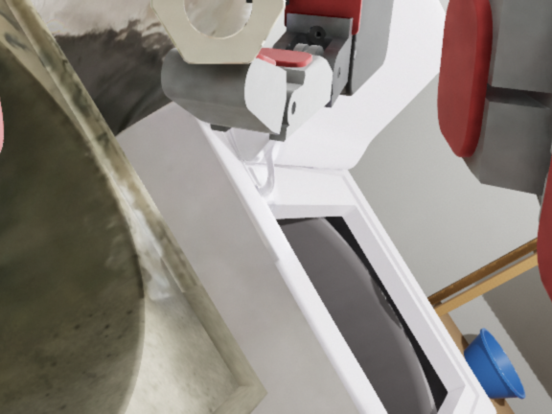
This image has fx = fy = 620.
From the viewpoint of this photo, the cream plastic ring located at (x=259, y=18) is 20 centimetres away.
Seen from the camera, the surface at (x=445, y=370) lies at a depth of 120 centimetres.
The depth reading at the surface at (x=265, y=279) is 78 centimetres.
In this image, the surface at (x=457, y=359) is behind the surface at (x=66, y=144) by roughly 58 centimetres.
